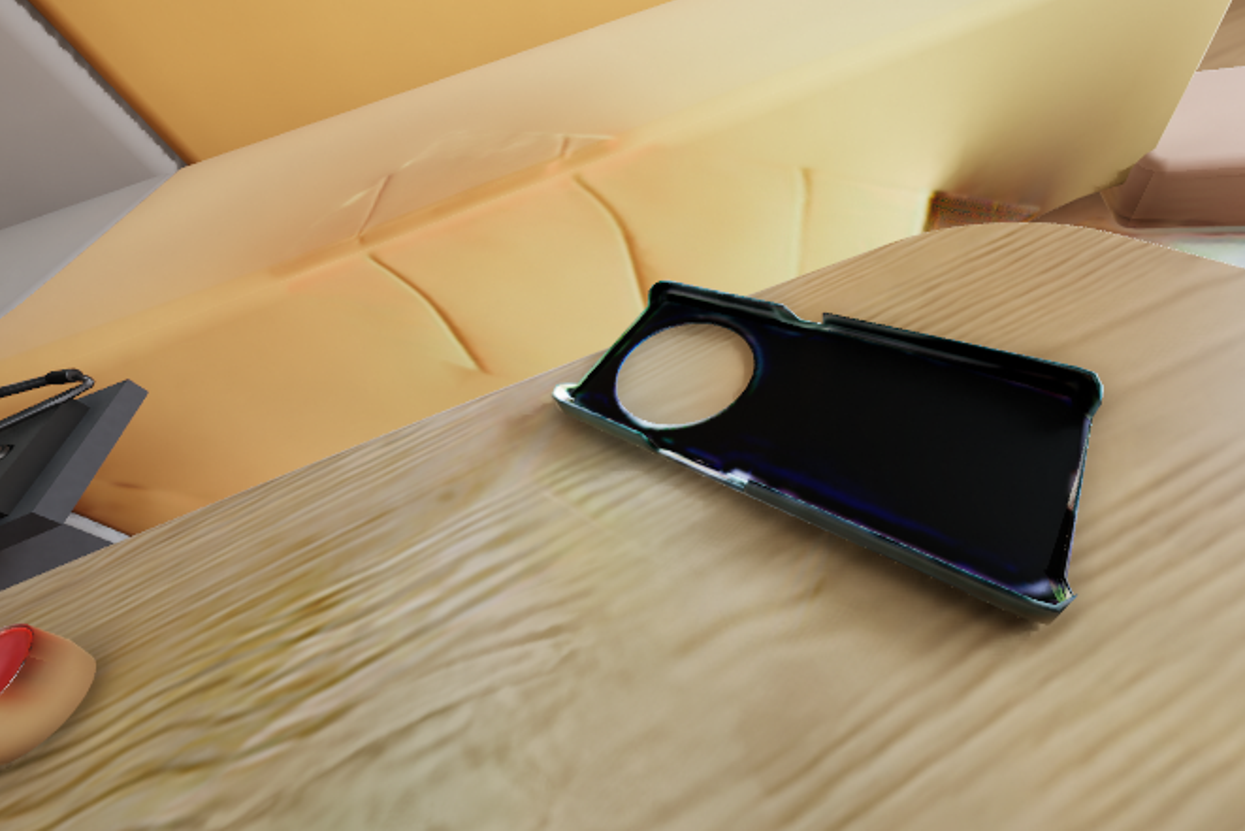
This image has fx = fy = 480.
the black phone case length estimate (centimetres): 16.5
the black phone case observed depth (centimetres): 14.5
